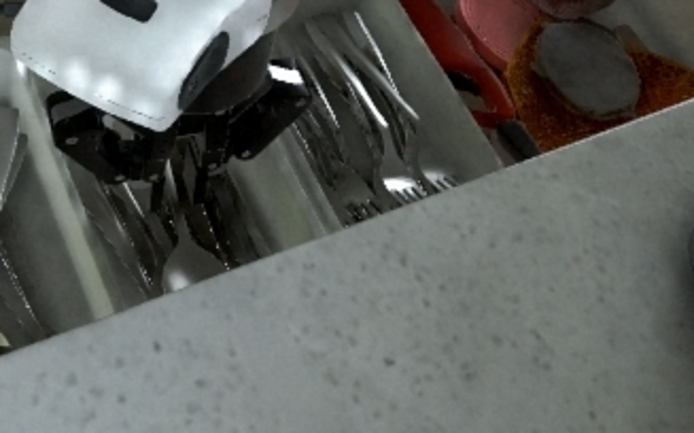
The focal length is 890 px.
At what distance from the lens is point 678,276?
0.416 meters

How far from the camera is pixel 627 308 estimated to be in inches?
15.83

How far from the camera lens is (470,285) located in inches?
15.32

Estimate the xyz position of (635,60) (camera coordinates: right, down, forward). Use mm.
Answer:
(222, -121, 685)

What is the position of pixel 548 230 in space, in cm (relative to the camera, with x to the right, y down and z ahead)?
(9.2, 0.5, 41.2)

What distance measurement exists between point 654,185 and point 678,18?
0.320 metres

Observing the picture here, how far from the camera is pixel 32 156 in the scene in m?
0.537

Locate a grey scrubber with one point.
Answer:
(593, 49)

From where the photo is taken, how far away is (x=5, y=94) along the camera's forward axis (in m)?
0.550

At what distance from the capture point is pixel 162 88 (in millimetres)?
303

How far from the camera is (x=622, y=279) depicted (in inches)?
16.10

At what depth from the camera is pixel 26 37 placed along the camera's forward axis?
0.304 metres
